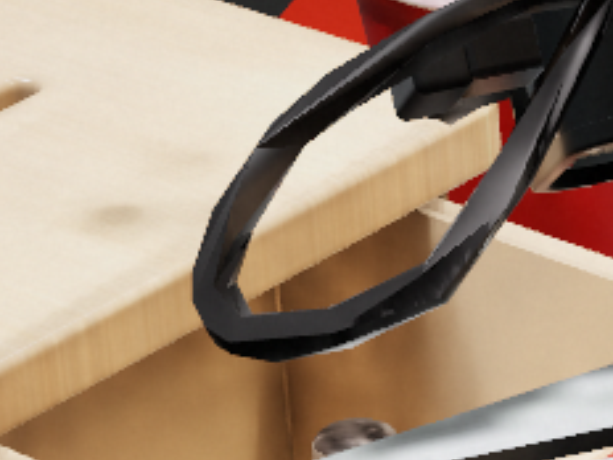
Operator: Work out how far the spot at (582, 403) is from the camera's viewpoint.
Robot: 51 cm
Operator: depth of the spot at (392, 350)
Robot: 77 cm
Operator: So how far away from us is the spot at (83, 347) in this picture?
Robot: 69 cm
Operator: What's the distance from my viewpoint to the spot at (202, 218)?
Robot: 72 cm
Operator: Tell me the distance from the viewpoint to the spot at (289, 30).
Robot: 79 cm
